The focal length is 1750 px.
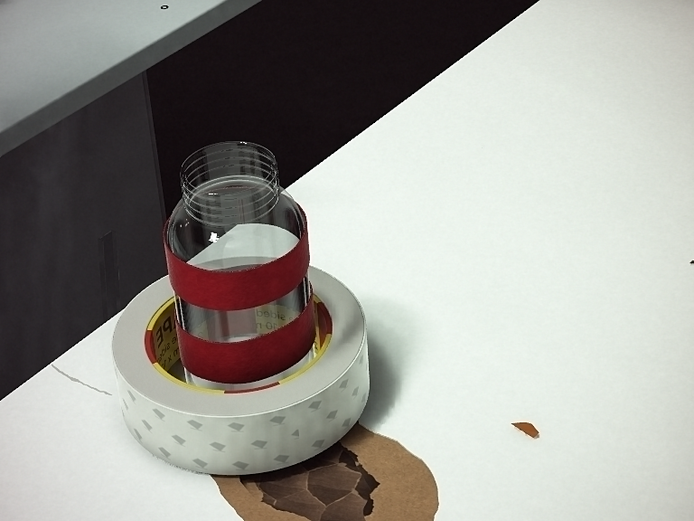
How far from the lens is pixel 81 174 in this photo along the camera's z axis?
1.280 meters

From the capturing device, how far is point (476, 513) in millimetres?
736

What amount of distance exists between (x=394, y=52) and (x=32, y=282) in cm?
133.7

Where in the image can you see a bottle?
(240, 223)

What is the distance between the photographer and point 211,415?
2.433 feet

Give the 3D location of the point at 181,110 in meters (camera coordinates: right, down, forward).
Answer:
(-0.231, -0.208, 2.446)

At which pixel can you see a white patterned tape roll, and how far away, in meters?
[303, 429], 0.755 meters

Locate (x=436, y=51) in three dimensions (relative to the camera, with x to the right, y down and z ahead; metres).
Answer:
(0.129, -0.303, 2.542)

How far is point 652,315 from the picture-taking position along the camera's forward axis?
83.5 centimetres

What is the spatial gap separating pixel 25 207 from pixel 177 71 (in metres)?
1.308

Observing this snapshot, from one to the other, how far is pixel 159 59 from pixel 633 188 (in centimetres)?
31.7

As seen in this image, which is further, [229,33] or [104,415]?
[229,33]

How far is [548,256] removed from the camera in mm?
877

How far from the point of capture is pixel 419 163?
951mm

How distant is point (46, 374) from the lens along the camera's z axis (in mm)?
823

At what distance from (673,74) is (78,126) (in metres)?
0.455

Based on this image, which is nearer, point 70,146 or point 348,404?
point 348,404

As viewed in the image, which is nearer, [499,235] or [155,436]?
[155,436]

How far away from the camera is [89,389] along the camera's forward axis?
0.813 metres
